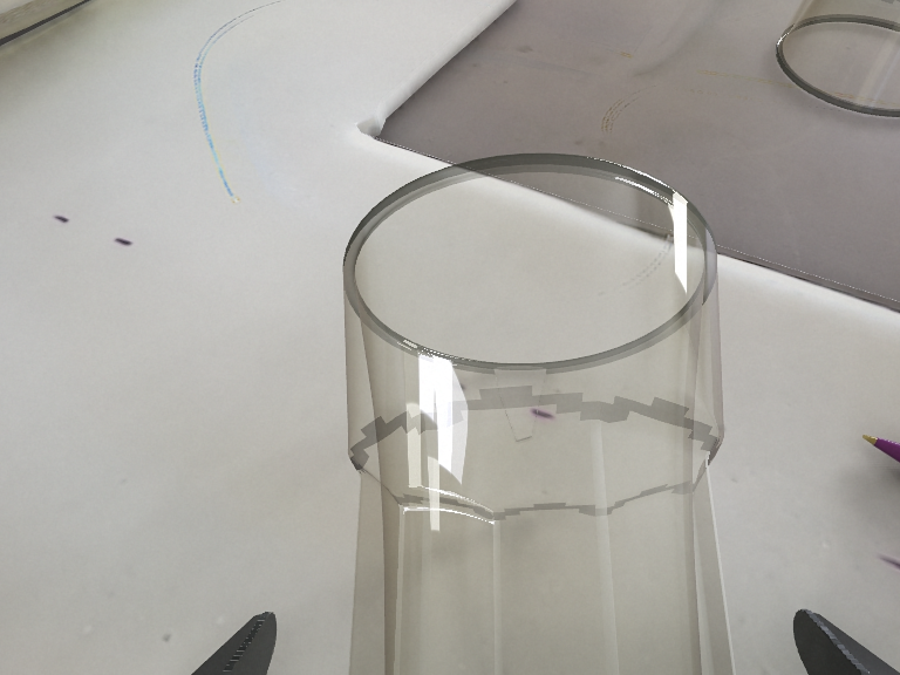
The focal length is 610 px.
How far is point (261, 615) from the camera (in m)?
0.097
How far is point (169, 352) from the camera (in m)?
0.190
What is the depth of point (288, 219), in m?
0.224
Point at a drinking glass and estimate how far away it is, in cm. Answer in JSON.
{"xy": [563, 485], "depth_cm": 9.1}
